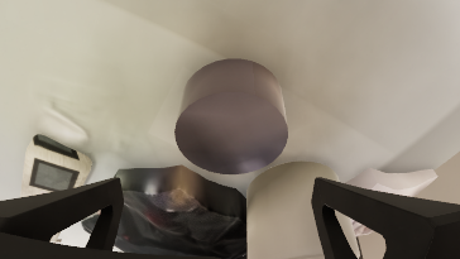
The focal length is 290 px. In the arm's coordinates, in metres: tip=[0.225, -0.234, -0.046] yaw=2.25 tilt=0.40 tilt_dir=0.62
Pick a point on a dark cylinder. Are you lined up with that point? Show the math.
Dark cylinder: pixel (216, 116)
Going straight down, the gripper lands at: (218, 153)
Error right in the image ≈ -0.001 m
Error up in the image ≈ 0.023 m
Image right, in the arm's axes = (cos(yaw), sin(yaw)) = (cos(2.25), sin(2.25)) = (-0.628, 0.778)
Image up, in the arm's axes = (-sin(yaw), cos(yaw)) = (-0.778, -0.628)
Move = error right × image right + error up × image up = -0.001 × (-0.628, 0.778) + 0.023 × (-0.778, -0.628) = (-0.017, -0.015) m
Goal = tip + move = (0.225, -0.234) + (-0.017, -0.015) = (0.208, -0.249) m
Length of the move = √((-0.017)² + (-0.015)²) = 0.023 m
Lined up (within 0.02 m)? 0.023 ≥ 0.02, so no
